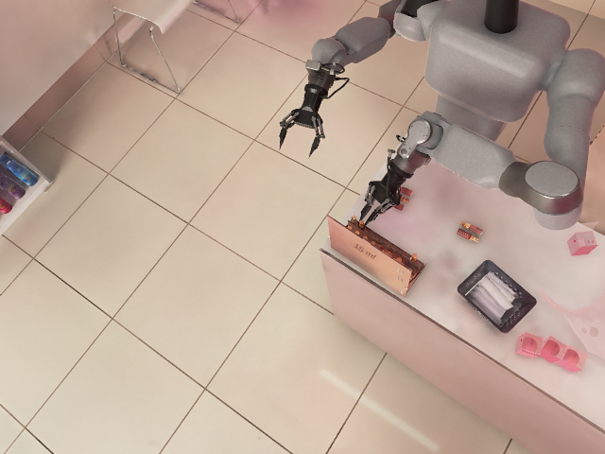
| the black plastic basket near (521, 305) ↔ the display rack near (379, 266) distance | 0.38 m |
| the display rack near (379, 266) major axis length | 0.27 m |
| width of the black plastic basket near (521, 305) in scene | 0.16 m |
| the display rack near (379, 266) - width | 0.11 m |
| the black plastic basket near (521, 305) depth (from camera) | 1.27 m |
